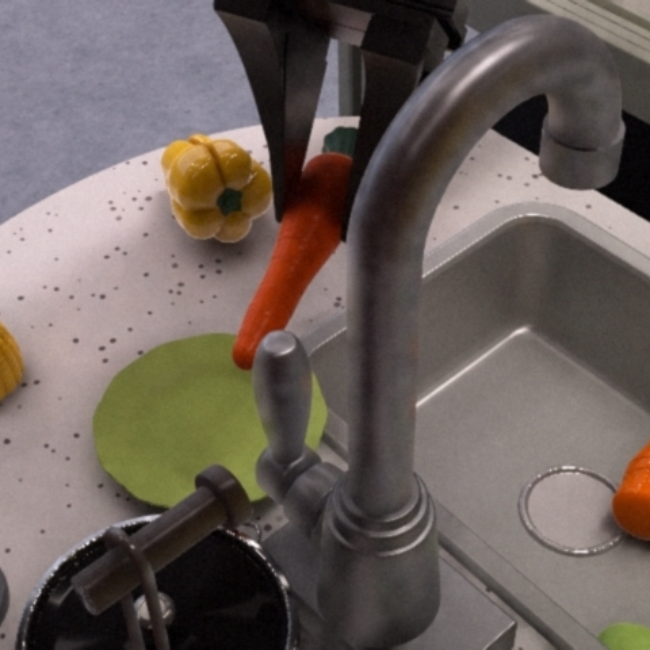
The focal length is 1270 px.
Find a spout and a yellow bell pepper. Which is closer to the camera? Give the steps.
Spout: at (374, 262), depth ≈ 33.6 cm
Yellow bell pepper: at (207, 192), depth ≈ 59.8 cm
Comparison: 33.6 < 59.8
Answer: spout
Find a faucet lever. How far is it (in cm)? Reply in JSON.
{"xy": [280, 374], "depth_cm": 42.6}
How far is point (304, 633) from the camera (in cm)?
47.8
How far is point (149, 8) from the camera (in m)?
1.815
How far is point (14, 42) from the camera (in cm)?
176.6
